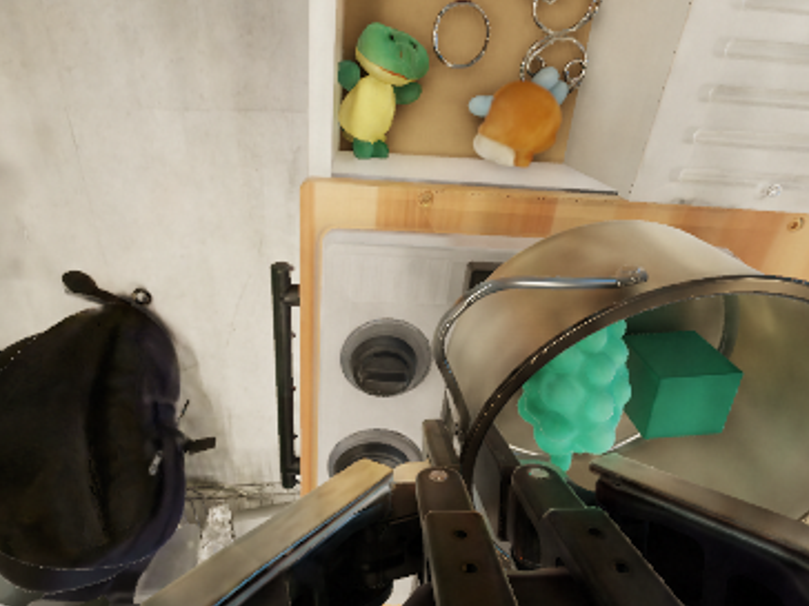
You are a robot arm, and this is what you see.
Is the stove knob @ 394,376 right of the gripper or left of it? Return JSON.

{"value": "left"}

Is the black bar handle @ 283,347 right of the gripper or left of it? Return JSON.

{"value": "left"}

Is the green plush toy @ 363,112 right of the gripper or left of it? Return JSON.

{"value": "left"}

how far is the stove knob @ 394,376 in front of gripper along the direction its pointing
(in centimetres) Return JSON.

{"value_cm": 8.5}

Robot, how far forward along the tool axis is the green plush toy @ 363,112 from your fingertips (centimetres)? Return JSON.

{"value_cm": 13.0}

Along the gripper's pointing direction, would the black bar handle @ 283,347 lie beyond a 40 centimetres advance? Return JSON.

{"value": false}

